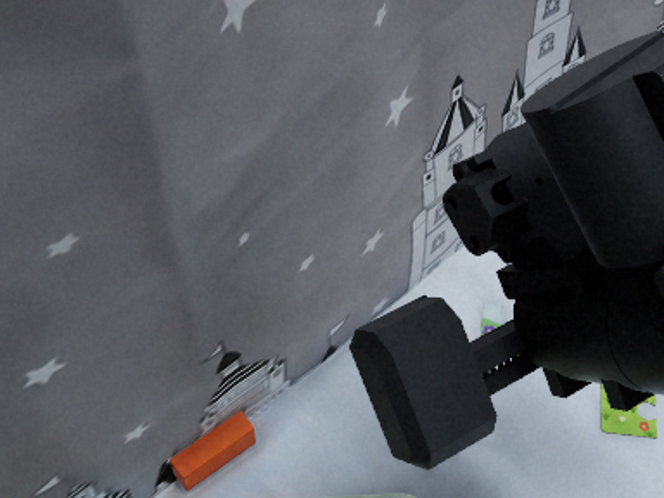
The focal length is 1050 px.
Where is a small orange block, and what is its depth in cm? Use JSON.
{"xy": [227, 448], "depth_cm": 69.7}
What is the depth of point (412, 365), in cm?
41.2
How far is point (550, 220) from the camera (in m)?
0.41
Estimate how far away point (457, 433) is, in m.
0.42
